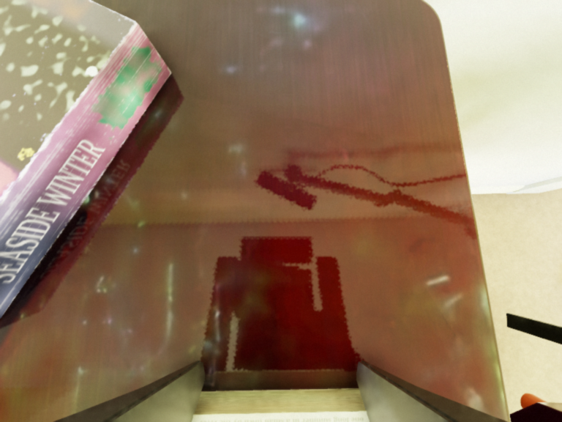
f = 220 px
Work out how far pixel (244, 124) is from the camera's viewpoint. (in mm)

134mm from the camera.

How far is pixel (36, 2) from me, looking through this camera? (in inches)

It's 4.4in away.

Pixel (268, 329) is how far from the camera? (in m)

I'd estimate 0.115m.

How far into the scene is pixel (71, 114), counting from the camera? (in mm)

Somewhere near 103mm.

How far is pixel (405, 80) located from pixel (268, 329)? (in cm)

16.8cm

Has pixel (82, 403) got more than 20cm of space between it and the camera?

No

